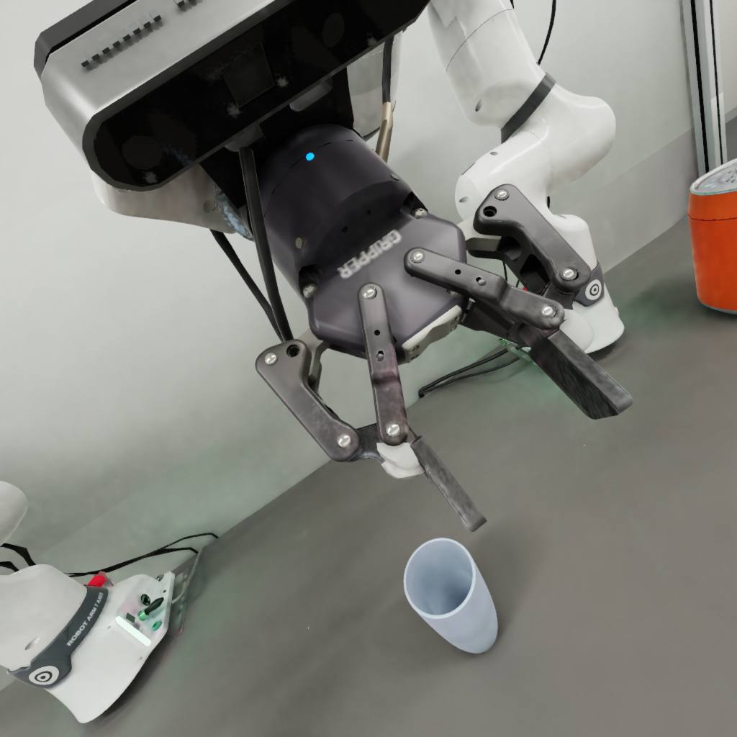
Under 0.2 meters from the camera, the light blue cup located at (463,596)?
No.
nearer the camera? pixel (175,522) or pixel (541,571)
Pixel (541,571).
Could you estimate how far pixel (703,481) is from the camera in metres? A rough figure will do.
0.37 meters.
